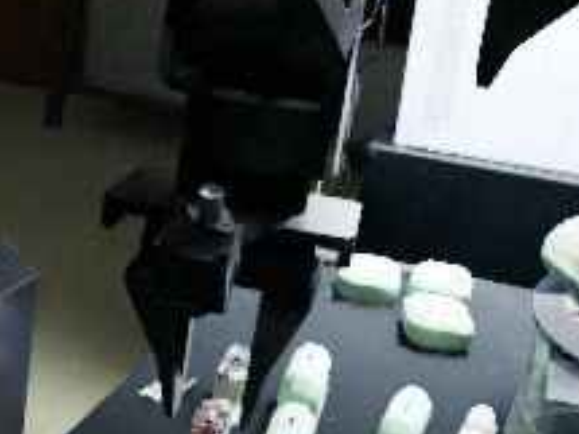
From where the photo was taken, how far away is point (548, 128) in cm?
80.9

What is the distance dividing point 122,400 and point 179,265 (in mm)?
209

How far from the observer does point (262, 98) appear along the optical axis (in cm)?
39.0

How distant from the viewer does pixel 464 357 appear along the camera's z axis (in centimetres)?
63.9

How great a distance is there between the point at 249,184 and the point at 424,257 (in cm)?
46.0

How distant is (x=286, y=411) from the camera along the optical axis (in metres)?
0.47

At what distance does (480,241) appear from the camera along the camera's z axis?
827 millimetres

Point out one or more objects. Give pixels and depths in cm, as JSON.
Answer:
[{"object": "pale green case", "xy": [424, 314], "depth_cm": 64.4}]

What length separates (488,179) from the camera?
0.81 meters

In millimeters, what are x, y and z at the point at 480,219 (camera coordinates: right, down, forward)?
(157, 2, 823)

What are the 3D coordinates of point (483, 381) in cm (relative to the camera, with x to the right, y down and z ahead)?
(11.7, 9.9, 60.6)

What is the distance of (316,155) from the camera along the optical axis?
397 mm

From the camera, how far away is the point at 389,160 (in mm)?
832

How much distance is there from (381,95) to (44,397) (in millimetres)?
1278
